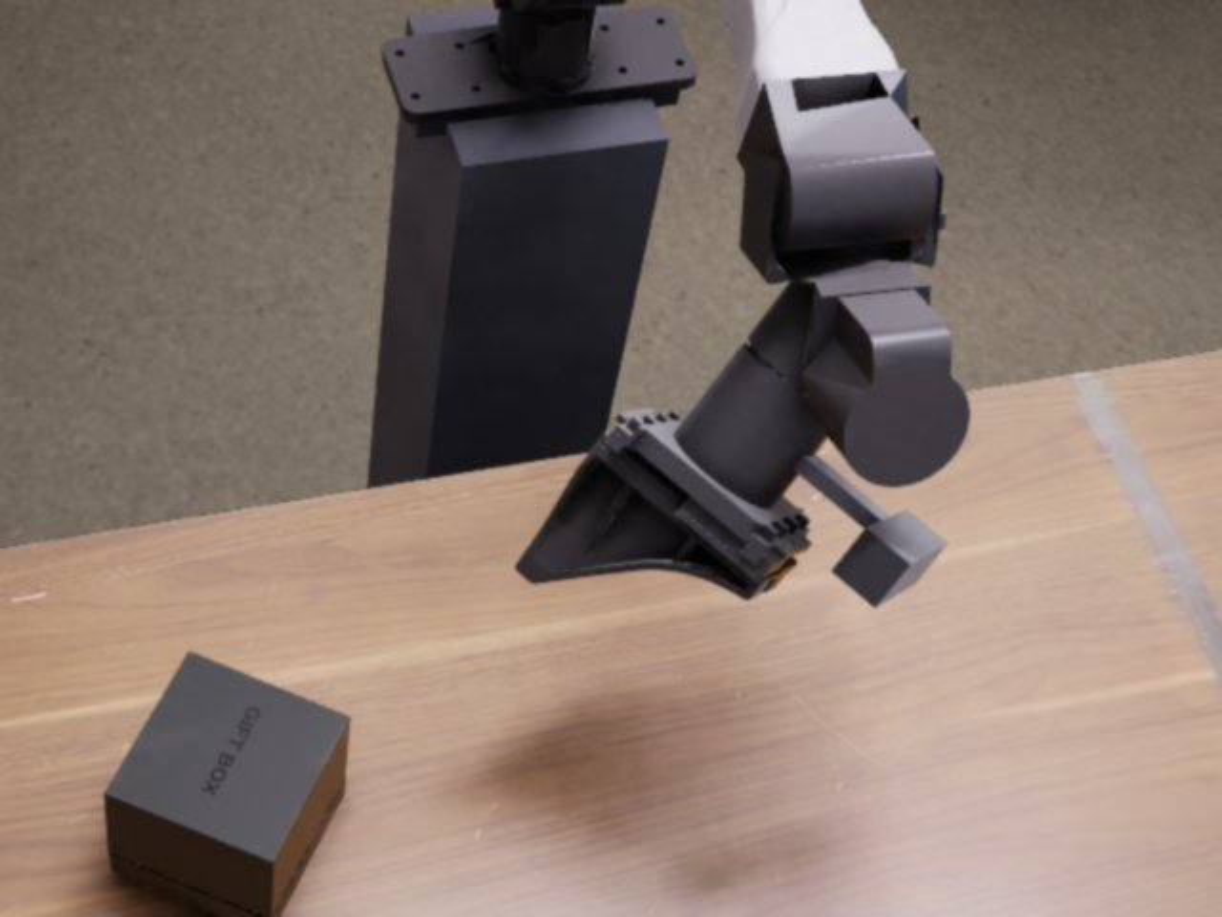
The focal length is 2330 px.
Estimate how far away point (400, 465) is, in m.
1.832
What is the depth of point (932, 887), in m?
1.215
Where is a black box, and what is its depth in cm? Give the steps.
Location: (207, 772)
Opposite edges: (184, 882), (266, 682)
Size in pixels = √((266 - 184)² + (882 - 682)²) = 216 px
Real size ≈ 10.4 cm
Depth = focal length × real size / size in pixels = 2330 × 10.4 / 216 = 112.2 cm
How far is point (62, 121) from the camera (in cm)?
264.0
